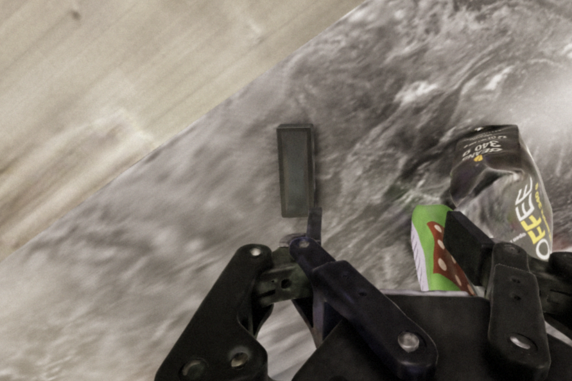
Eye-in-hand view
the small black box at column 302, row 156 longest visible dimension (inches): 4.8
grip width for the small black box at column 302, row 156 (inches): 1.8
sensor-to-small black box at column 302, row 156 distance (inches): 13.8
